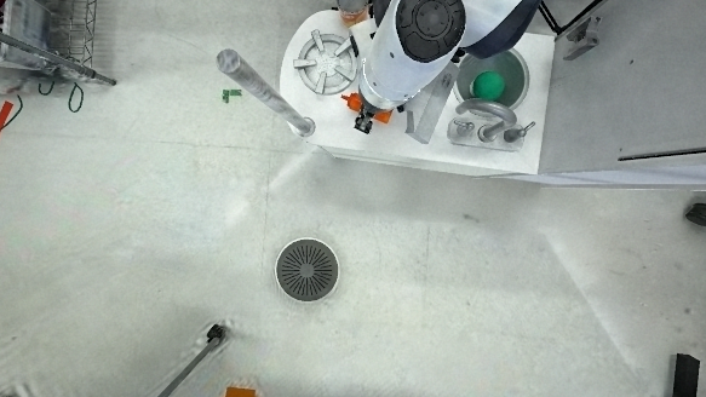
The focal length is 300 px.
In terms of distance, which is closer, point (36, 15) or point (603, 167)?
point (603, 167)

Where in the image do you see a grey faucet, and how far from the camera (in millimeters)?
(494, 130), 554 millimeters

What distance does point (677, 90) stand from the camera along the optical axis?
34.0cm

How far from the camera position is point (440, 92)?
0.45 meters

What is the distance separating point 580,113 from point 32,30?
5.030 ft

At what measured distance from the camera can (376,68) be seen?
1.110ft

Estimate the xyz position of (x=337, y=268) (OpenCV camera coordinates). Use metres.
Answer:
(-0.054, 0.249, 1.120)

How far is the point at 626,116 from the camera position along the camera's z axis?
1.348 ft

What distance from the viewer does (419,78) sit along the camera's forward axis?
31.1 centimetres

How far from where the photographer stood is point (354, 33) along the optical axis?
40.5 centimetres

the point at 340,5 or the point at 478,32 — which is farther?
the point at 340,5

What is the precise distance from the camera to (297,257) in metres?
1.12

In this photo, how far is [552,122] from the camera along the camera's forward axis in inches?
23.31

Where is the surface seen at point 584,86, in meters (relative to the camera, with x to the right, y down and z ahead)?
(0.411, -0.200, 0.506)

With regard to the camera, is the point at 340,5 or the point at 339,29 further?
the point at 339,29

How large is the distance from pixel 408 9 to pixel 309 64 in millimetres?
402

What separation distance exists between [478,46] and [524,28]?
5.1 centimetres

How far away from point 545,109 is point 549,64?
0.10 meters
